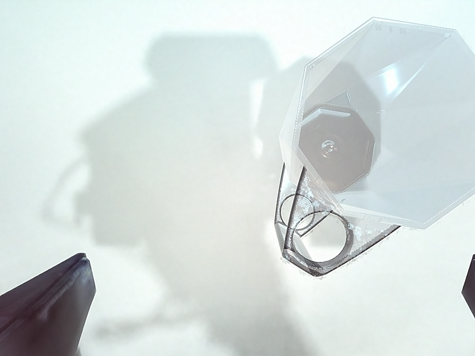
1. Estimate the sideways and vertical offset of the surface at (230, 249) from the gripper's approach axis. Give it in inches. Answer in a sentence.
You'd move 0.6 inches to the left and 3.2 inches down.
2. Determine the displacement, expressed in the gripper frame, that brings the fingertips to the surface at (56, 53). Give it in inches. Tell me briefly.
5.3 inches to the left, 1.6 inches up and 7.3 inches forward.
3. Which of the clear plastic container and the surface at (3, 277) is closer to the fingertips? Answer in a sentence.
The clear plastic container is the closer one.
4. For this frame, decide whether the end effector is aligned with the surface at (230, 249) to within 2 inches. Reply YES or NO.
NO
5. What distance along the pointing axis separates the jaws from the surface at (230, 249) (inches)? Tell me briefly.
5.2 inches or so.
